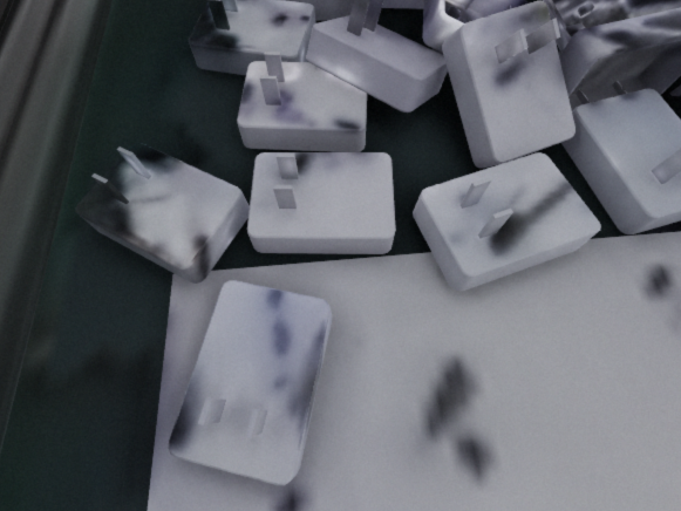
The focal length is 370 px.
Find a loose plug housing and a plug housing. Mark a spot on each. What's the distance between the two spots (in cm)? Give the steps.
Loose plug housing: at (347, 212), depth ~ 13.5 cm
Plug housing: at (169, 199), depth ~ 13.8 cm
Offset in the image plane ~ 6.6 cm
Depth offset = 13.8 - 13.5 = 0.3 cm
Distance = sqrt(offset in the image plane**2 + depth offset**2) = sqrt(6.6**2 + 0.3**2) = 6.6 cm
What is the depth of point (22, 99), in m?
0.178
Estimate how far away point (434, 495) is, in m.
0.111
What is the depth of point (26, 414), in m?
0.126
